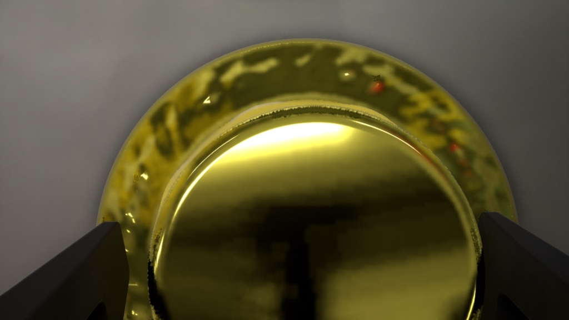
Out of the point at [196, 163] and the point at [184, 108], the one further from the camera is the point at [184, 108].
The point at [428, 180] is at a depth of 8.5 cm.
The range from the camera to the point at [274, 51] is 14.5 cm.
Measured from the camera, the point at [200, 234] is 8.5 cm away.
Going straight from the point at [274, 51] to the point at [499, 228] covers 7.3 cm.
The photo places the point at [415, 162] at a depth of 8.5 cm.
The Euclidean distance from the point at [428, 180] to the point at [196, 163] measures 3.4 cm.
